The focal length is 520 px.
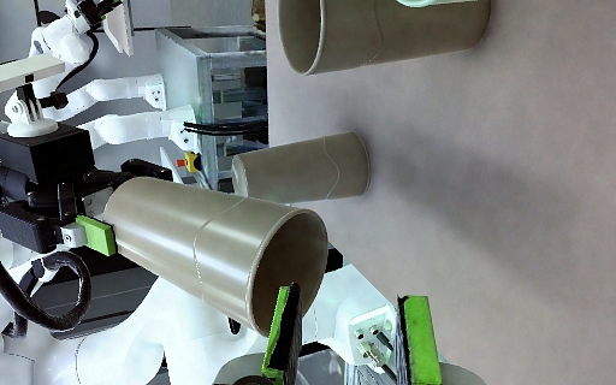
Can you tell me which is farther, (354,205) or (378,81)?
(354,205)

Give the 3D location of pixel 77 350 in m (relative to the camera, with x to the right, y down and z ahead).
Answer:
(-0.384, 0.264, 0.859)

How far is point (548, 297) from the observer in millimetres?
419

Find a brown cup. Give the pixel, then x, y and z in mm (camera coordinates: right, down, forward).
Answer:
(148, 227), at (-113, 25, 366)

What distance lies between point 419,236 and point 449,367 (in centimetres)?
45.2

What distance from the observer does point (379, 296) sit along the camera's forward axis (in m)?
0.914

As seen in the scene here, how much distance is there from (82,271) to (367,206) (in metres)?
0.363

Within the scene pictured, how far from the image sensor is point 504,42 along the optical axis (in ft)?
1.373

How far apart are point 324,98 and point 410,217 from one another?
249mm

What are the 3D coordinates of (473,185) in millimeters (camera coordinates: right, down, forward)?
(154, -6, 480)

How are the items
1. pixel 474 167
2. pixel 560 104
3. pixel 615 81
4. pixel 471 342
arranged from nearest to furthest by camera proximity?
1. pixel 615 81
2. pixel 560 104
3. pixel 474 167
4. pixel 471 342

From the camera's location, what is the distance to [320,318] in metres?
0.884

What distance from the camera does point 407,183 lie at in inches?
22.93

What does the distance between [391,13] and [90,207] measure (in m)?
0.294

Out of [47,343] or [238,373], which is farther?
[47,343]

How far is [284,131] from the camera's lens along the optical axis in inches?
36.23

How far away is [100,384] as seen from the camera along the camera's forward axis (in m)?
0.838

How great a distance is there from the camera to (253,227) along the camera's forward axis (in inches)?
12.69
